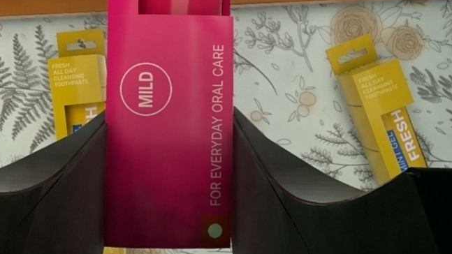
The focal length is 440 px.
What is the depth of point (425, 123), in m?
0.344
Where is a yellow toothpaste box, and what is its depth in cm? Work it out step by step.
Position in the image: (397, 144)
Endpoints: (351, 118), (411, 95)
Span in pixels = sqrt((411 - 351)^2 + (118 - 95)^2) = 64 px
Real span: about 4.6 cm
Depth = focal length * real span / span in pixels = 440 * 4.6 / 64 = 31.6 cm
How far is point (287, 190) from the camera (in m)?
0.074
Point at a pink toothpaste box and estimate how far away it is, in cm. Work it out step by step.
Position in the image: (154, 132)
Endpoints: (106, 70), (233, 72)
Span in pixels = sqrt((233 - 106)^2 + (72 - 70)^2) = 127 px
Real span: about 3.5 cm
Depth = focal length * real span / span in pixels = 440 * 3.5 / 127 = 12.1 cm
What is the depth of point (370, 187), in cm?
34.5
